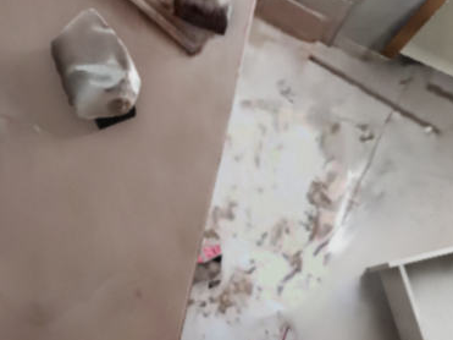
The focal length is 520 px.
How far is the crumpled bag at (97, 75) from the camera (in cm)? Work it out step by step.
Physical size ≈ 14.2 cm
Opposite edges: (73, 20), (115, 115)
Apparent size = √((115 − 73)² + (115 − 20)²) = 104 px
Depth = focal length × physical size ÷ apparent size = 520 × 14.2 ÷ 104 = 71.0 cm
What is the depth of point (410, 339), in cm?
170.3
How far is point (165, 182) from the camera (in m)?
0.696
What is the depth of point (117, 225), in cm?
66.4
